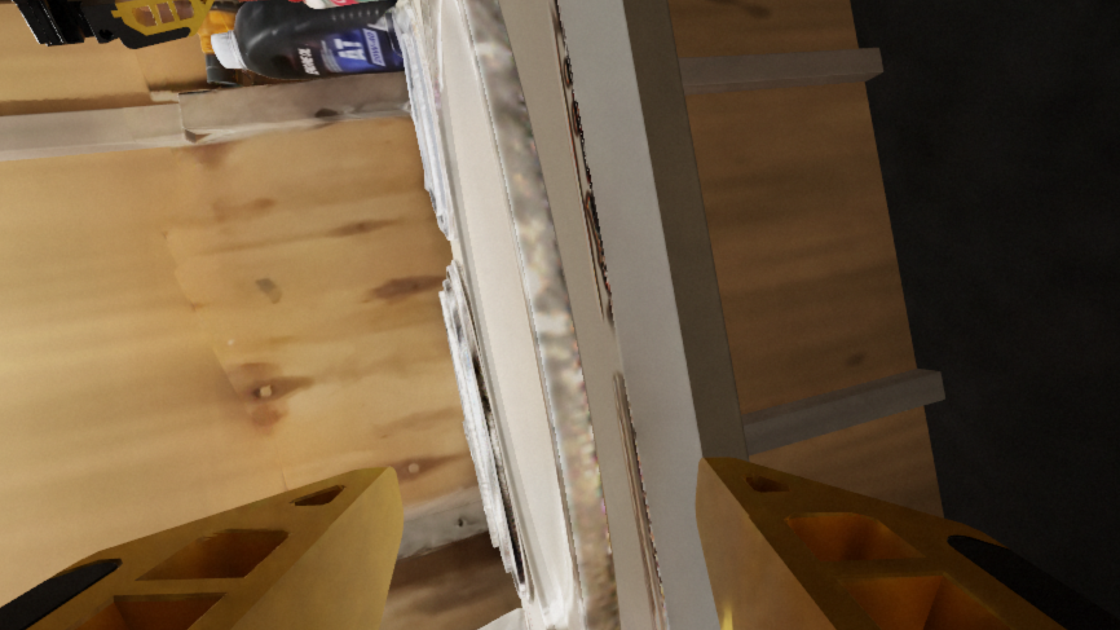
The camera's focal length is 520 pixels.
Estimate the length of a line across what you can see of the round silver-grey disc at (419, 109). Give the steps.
True span: about 19.8 cm
Edges: (404, 33), (440, 214)
Span in the image = sqrt((440 - 404)^2 + (214 - 33)^2) = 185 px
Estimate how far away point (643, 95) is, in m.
0.256
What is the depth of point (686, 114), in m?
0.261
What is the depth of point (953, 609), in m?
0.052
